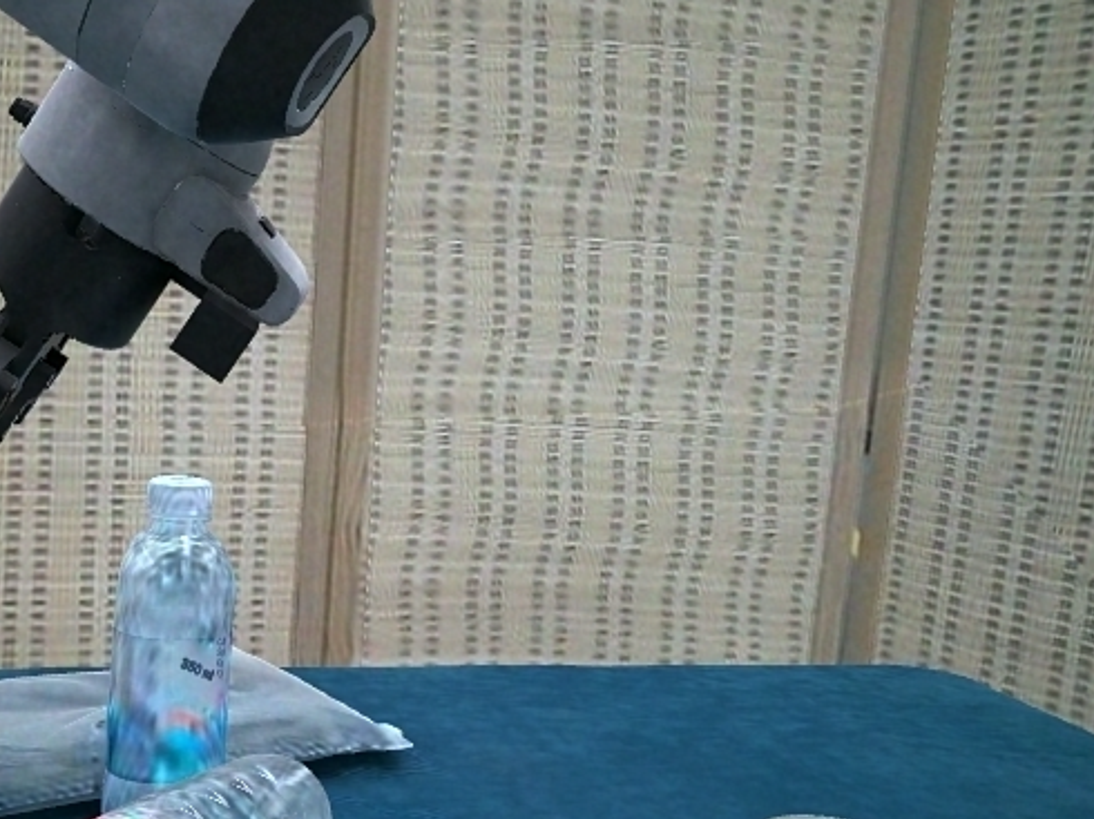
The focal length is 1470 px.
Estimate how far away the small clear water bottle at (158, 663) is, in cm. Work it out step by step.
Actual span ≈ 5.4 cm
Edges: (111, 660), (229, 668)
Span in the image = √((229 − 111)² + (668 − 660)²) = 118 px
Distance from the camera = focal length × actual span / span in the image = 1470 × 5.4 / 118 = 67.3 cm
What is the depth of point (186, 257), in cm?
57.9
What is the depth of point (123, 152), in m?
0.56
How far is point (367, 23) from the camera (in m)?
0.51
